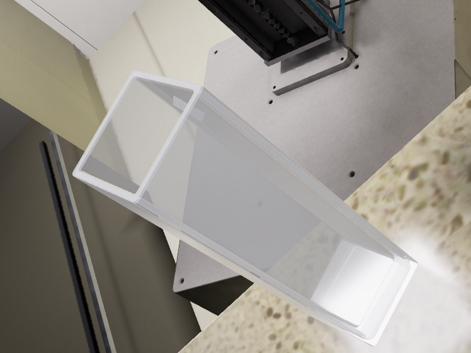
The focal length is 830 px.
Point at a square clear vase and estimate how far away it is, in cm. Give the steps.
Position in the image: (296, 233)
Edge pixels: (221, 263), (285, 154)
Apparent size = √((285 − 221)² + (263 − 154)²) = 126 px
True size ≈ 8.0 cm
Depth = focal length × true size / apparent size = 830 × 8.0 / 126 = 52.7 cm
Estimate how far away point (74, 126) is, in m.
2.302
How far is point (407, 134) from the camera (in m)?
1.284
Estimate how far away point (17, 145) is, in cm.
188.3
